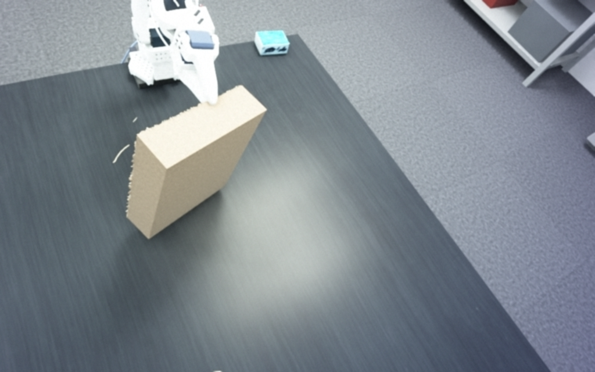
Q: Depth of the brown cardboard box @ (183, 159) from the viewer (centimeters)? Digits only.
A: 40.8
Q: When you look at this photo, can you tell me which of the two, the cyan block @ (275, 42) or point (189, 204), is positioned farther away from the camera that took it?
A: cyan block @ (275, 42)
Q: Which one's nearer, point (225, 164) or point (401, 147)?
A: point (225, 164)
